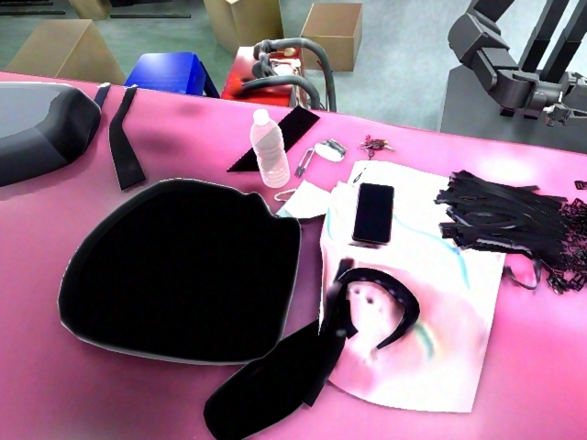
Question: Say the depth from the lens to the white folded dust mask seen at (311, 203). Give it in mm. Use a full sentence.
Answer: Seen from the camera, the white folded dust mask seen at (311, 203) lies at a depth of 851 mm.

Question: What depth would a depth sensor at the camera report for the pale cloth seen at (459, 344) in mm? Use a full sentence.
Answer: In camera coordinates, the pale cloth seen at (459, 344) has a depth of 665 mm.

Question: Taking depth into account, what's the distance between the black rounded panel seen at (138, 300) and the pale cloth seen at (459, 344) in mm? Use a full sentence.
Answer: The Euclidean distance from the black rounded panel seen at (138, 300) to the pale cloth seen at (459, 344) measures 605 mm.

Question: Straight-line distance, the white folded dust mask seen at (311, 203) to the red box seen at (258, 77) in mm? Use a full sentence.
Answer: The estimated distance from the red box seen at (258, 77) to the white folded dust mask seen at (311, 203) is 749 mm.

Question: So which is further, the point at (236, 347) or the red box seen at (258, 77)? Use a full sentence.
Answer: Comparing the point at (236, 347) with the red box seen at (258, 77), the object at greater depth is the red box seen at (258, 77).

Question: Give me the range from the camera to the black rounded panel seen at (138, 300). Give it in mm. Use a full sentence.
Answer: The distance from the camera to the black rounded panel seen at (138, 300) is 715 mm.

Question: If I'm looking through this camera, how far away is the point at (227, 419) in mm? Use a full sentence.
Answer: Seen from the camera, the point at (227, 419) lies at a depth of 624 mm.

